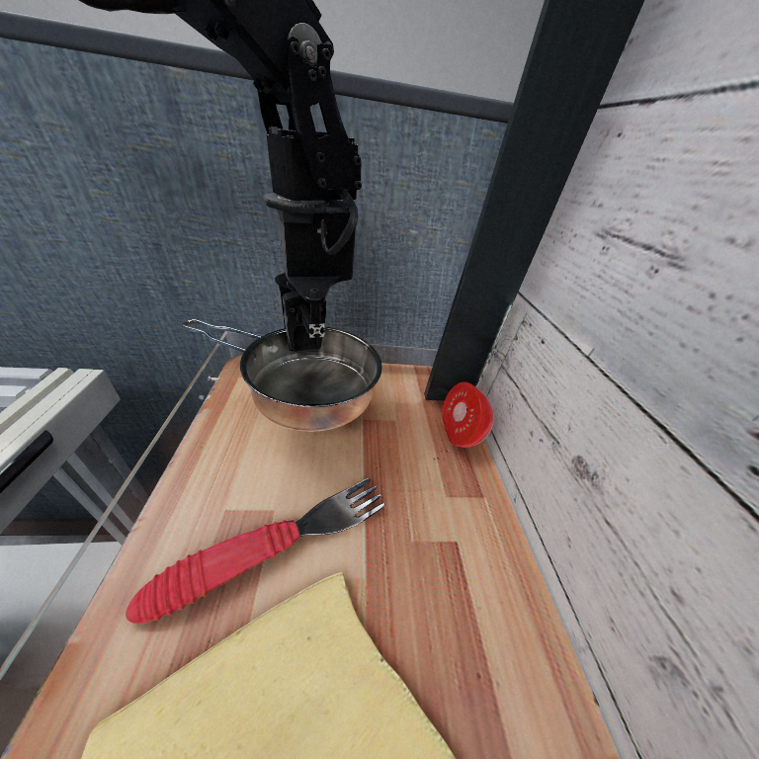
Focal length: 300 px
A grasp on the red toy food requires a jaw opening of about 0.048m.
